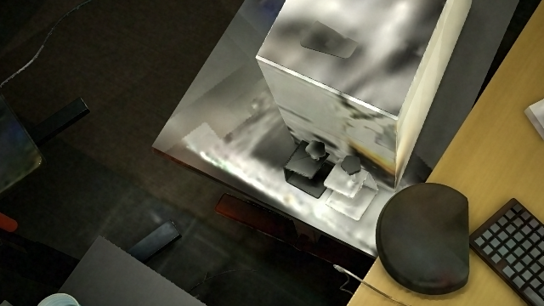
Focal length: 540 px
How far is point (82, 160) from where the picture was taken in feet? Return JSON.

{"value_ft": 6.8}

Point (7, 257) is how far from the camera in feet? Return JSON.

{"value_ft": 4.3}

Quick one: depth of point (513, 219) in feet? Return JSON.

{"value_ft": 3.3}

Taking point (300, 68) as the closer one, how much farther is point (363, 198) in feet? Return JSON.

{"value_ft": 1.0}

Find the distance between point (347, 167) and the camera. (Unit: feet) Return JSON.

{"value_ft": 3.6}

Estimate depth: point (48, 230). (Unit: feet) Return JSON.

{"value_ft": 6.5}

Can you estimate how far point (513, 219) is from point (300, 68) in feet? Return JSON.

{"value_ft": 1.7}

